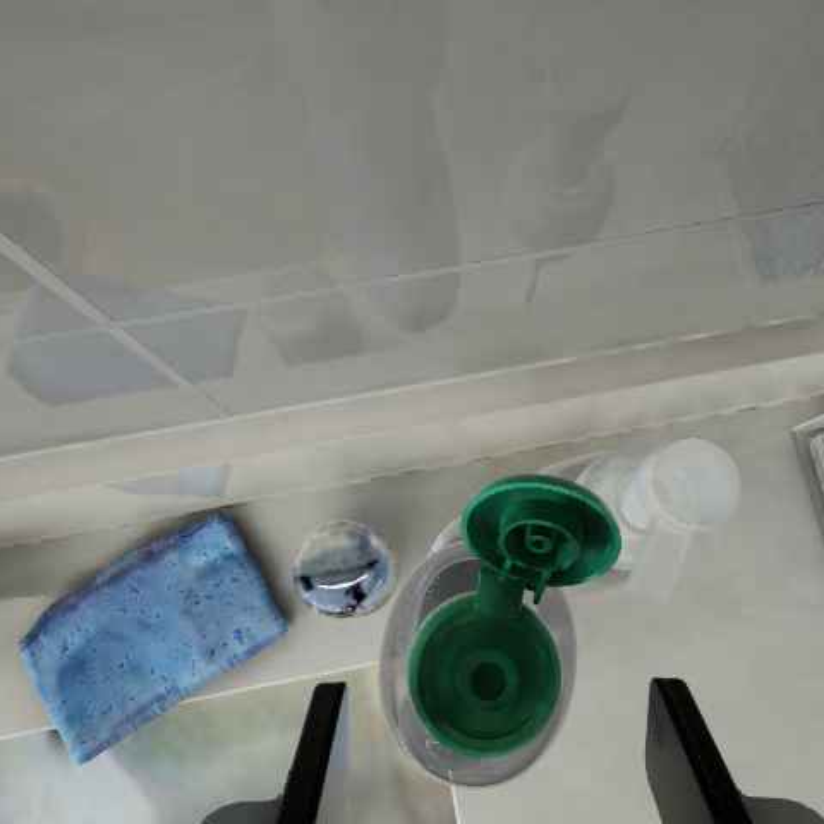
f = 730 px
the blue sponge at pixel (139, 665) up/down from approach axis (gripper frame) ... Down by 4.2 inches
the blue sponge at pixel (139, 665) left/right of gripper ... Left
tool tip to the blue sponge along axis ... 6.6 inches
